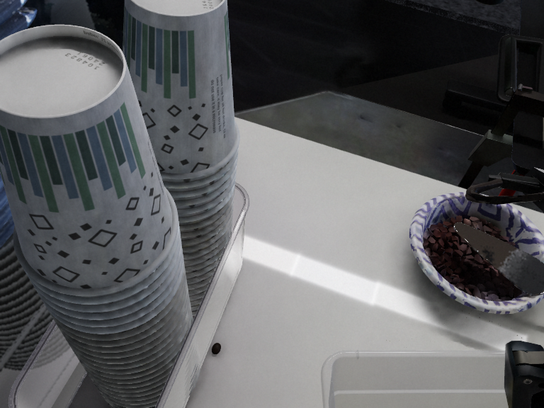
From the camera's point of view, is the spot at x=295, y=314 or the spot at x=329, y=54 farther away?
the spot at x=329, y=54
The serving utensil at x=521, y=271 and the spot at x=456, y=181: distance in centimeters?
137 centimeters
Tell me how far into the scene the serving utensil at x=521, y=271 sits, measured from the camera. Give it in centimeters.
54 centimeters
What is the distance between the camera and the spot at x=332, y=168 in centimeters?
66 centimeters
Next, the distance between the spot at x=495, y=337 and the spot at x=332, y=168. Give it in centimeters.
26 centimeters
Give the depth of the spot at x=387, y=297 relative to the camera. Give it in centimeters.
56 centimeters
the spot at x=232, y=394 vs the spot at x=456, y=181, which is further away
the spot at x=456, y=181
